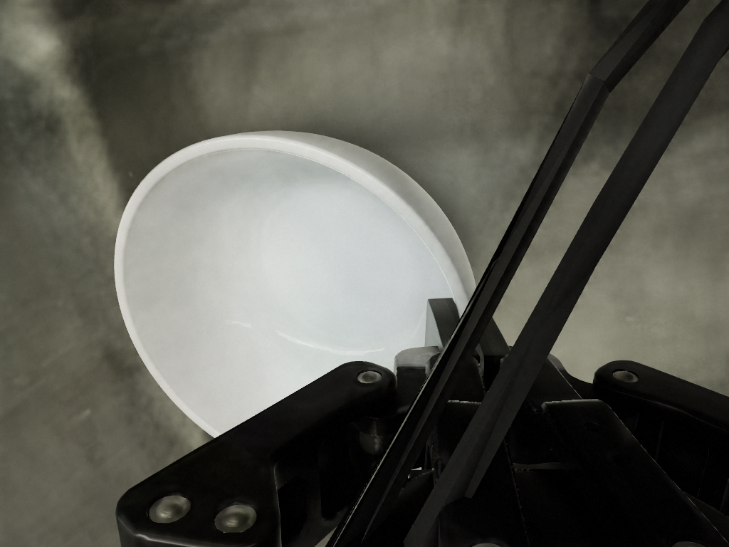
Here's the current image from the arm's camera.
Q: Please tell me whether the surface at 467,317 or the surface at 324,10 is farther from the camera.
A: surface at 324,10
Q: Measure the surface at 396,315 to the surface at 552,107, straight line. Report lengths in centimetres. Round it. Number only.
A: 9
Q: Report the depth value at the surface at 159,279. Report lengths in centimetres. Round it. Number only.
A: 21
